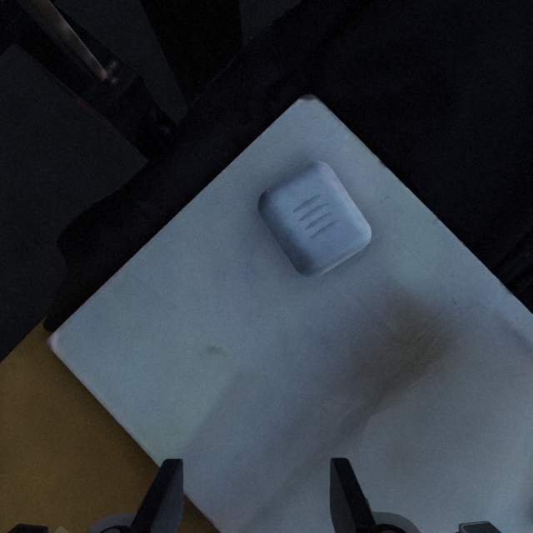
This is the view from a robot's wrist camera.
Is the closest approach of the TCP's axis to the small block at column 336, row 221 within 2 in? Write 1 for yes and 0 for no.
0
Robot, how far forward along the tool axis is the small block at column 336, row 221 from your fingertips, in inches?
Approx. 1.1 in.
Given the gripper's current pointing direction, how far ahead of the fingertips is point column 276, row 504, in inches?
Approx. 1.9 in.
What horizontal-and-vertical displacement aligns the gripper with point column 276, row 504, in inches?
Right 0.3 in, down 1.7 in.
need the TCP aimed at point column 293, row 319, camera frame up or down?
Up.
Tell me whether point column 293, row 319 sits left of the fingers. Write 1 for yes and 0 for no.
0
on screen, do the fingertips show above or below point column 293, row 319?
Below.
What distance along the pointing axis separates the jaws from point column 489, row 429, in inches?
Approx. 1.8 in.
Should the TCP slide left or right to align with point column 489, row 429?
Right.
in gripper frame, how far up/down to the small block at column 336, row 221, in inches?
Up 4.1 in.
